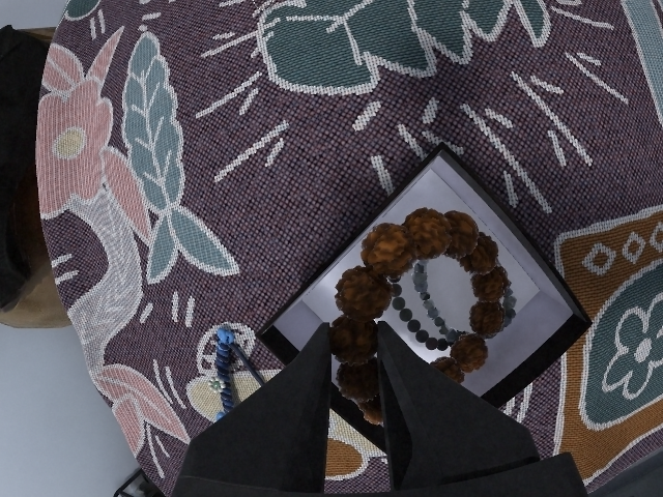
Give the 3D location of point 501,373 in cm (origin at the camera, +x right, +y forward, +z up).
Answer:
(8.4, 12.7, -6.1)

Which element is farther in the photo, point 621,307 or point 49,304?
point 49,304

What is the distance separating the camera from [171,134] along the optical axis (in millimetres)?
200

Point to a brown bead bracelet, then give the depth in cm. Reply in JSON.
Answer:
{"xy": [399, 250], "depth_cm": 10.1}

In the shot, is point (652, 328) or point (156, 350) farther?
point (156, 350)

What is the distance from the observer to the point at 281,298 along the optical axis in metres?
0.196

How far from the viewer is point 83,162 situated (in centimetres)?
22.9

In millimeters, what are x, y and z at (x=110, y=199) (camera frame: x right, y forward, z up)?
(-200, 226, 45)

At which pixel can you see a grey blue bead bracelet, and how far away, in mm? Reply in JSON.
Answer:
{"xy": [418, 267], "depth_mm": 159}

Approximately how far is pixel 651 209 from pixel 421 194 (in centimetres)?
17.0

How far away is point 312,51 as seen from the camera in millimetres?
169

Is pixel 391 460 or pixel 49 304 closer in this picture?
pixel 391 460

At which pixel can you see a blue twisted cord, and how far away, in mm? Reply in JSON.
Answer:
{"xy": [221, 363], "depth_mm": 202}

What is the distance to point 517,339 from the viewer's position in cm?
13.7

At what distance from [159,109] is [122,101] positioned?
0.189 ft

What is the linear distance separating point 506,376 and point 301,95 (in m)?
0.194

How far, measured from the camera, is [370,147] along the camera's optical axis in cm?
17.0

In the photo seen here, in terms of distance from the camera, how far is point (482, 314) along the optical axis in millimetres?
139

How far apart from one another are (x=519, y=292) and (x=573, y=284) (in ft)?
0.134

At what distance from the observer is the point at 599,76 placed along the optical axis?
124 millimetres
